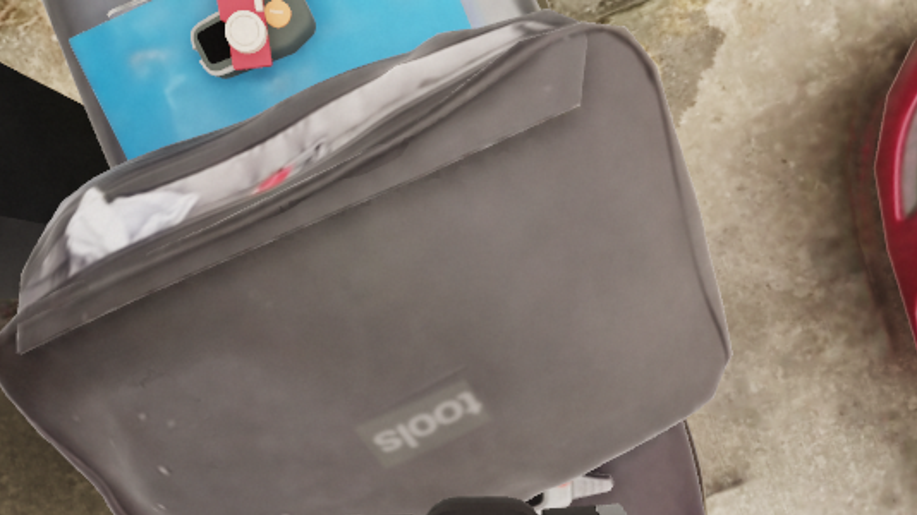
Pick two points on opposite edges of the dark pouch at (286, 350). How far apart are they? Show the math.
Actual span ~ 22.3 cm
Edges: (55, 446), (693, 184)
Span in the image = sqrt((693 - 55)**2 + (446 - 184)**2) = 690 px
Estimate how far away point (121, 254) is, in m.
0.125
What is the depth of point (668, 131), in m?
0.142
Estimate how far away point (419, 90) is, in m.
0.134
